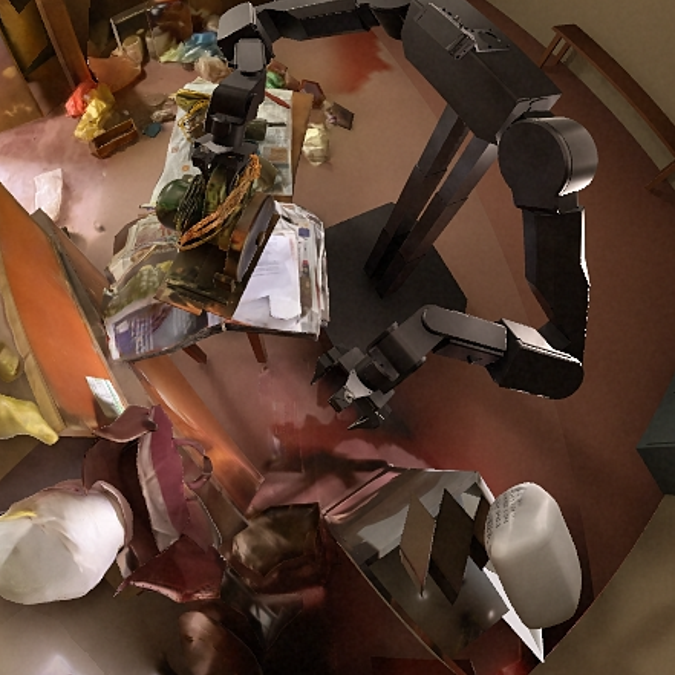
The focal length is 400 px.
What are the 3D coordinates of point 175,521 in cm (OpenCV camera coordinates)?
(-30.5, 34.5, 65.4)

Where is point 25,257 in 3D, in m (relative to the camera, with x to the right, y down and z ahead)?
(-0.634, -0.156, 0.626)

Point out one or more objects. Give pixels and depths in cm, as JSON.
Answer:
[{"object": "dark brown bag", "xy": [285, 531], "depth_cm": 146.6}, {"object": "printed white sack", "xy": [544, 583], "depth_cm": 49.1}, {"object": "dark red bag", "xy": [161, 559], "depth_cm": 61.5}]

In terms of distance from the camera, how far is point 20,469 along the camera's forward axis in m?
0.469

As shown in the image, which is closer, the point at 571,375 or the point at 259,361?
the point at 571,375

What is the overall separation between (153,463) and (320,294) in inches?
20.72

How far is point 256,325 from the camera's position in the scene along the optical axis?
0.889m

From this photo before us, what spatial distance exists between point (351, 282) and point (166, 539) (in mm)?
1176

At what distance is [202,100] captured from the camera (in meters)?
0.967

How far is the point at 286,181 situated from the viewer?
1.071m

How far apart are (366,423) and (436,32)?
59.0cm

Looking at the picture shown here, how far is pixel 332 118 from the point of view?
2.017 meters

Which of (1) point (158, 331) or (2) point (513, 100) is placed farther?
(1) point (158, 331)

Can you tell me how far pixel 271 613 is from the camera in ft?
4.546

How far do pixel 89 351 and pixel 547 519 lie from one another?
0.956 m

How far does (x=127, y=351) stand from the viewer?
0.863 meters

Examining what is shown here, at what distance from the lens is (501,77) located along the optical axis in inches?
17.15

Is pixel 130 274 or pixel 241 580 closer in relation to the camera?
pixel 130 274
